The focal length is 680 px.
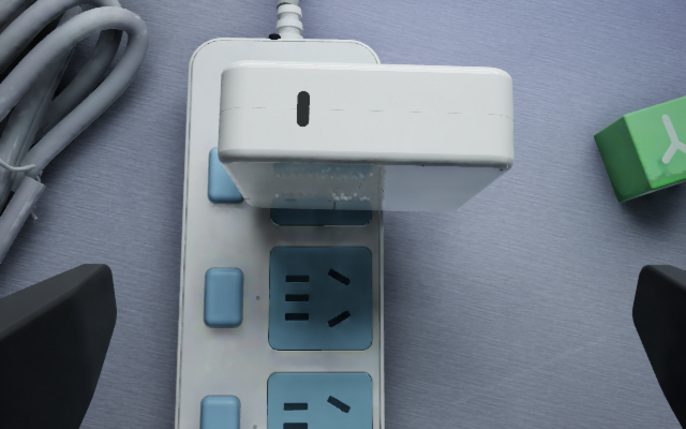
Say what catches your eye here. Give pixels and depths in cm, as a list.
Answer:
- green cube (643,153): 24.4 cm
- white plug adapter (450,139): 16.2 cm

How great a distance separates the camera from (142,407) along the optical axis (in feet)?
0.830

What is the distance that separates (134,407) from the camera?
0.830 feet

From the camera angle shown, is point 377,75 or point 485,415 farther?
point 485,415

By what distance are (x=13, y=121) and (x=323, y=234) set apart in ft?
0.388

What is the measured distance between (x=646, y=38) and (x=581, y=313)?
0.386ft

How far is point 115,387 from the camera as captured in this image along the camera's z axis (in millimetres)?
254

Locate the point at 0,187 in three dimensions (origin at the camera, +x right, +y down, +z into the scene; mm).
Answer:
(-120, -10, 238)

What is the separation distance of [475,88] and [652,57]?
0.155 m

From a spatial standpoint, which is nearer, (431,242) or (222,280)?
(222,280)

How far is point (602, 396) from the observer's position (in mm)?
259

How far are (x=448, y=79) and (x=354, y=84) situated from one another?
2.3 centimetres

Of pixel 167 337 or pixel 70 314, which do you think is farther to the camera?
pixel 167 337

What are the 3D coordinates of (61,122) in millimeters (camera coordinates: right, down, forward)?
(-104, -34, 252)

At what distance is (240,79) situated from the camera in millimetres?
163

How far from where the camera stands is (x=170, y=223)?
0.264 m

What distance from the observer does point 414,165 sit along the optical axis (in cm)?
16.3

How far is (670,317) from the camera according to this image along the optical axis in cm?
10.1
